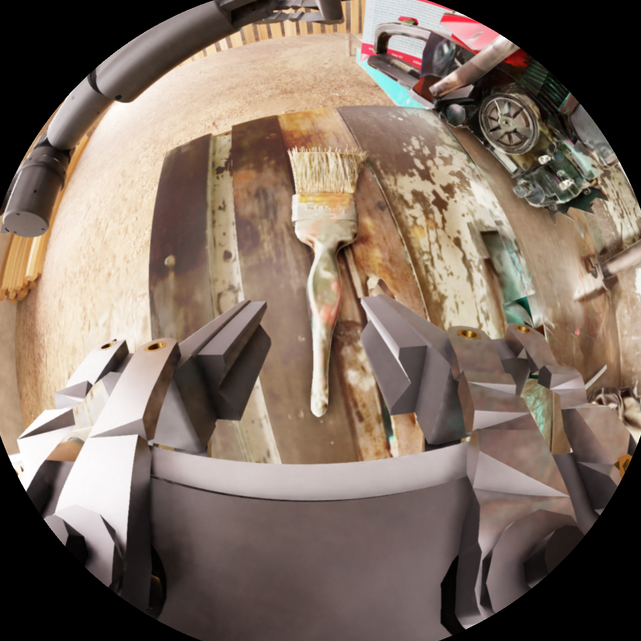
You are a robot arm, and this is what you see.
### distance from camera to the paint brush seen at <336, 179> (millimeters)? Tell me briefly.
Depth: 172 millimetres.

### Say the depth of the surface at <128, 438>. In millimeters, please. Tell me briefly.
Its depth is about 19 millimetres.

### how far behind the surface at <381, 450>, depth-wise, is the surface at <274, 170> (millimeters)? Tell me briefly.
36 millimetres, approximately.

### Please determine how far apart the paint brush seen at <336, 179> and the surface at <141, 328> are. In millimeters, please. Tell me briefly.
The distance is about 1448 millimetres.

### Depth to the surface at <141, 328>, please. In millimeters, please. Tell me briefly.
Looks like 1117 millimetres.

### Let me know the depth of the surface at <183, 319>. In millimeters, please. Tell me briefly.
The camera is 170 millimetres from the surface at <183, 319>.

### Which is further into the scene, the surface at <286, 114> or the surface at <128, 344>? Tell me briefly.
Farther: the surface at <128, 344>

